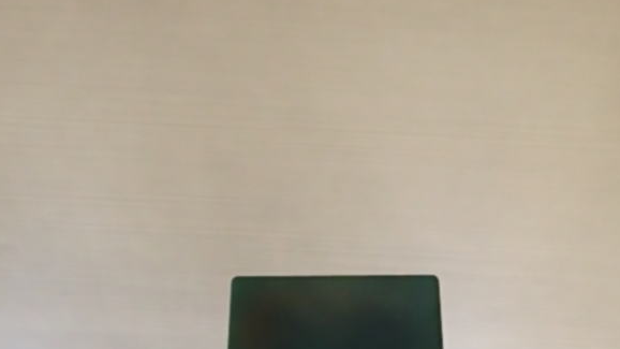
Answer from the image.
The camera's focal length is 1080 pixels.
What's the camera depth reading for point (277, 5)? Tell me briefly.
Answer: Looks like 0.150 m.
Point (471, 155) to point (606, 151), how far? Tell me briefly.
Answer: Roughly 0.022 m.
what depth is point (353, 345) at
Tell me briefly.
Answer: About 0.101 m from the camera.
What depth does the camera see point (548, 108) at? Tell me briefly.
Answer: About 0.171 m from the camera.
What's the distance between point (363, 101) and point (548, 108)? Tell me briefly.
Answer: Close to 0.029 m.
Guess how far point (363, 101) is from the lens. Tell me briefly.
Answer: The camera is 0.169 m from point (363, 101).
